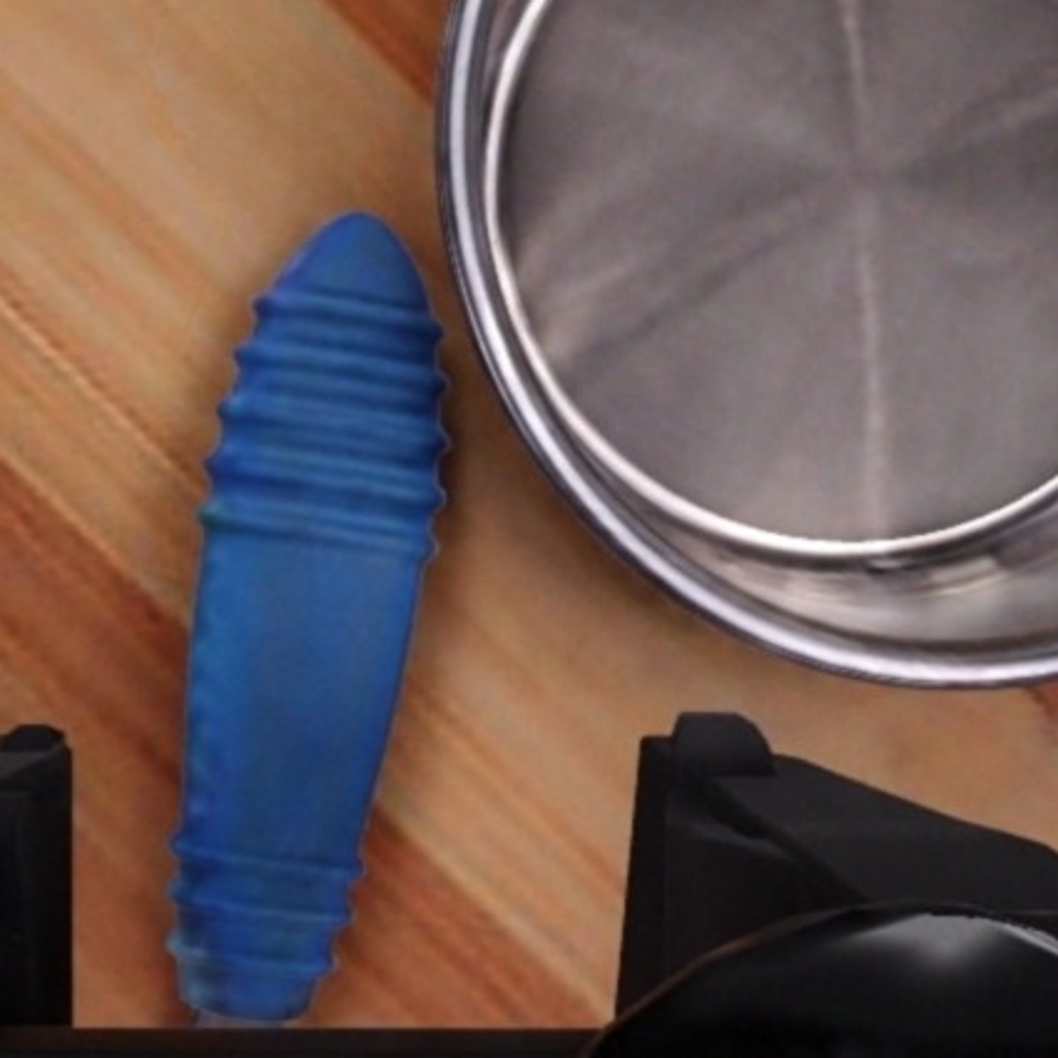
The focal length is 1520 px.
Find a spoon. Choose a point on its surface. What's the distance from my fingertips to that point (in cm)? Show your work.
Where the fingertips would meet: pixel (360, 884), depth: about 11.9 cm
Spoon: pixel (347, 506), depth: about 15.3 cm
Ahead = object depth - fingertip depth = 15.3 - 11.9 = 3.4 cm
Right of the fingertips: about -0.1 cm
Down from the fingertips: about -2.9 cm
Total distance = sqrt(ahead^2 + right^2 + down^2) = sqrt(3.4^2 + (-0.1)^2 + (-2.9)^2) = 4.5 cm
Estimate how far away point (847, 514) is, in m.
0.17
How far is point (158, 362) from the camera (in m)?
0.17
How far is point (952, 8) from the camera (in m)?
0.17
